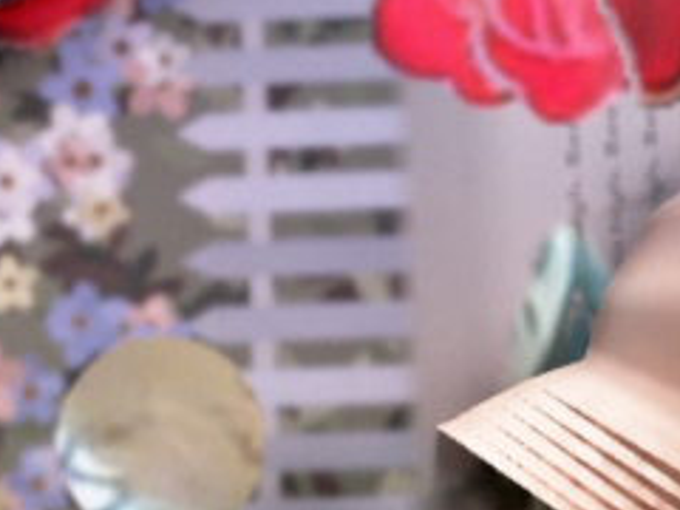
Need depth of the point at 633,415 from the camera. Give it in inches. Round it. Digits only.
3
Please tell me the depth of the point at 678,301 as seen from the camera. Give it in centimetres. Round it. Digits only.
9
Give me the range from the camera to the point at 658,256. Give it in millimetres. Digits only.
108
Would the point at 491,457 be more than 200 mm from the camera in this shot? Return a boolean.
false
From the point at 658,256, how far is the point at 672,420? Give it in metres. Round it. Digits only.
0.03
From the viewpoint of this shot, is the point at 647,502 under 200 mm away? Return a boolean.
true
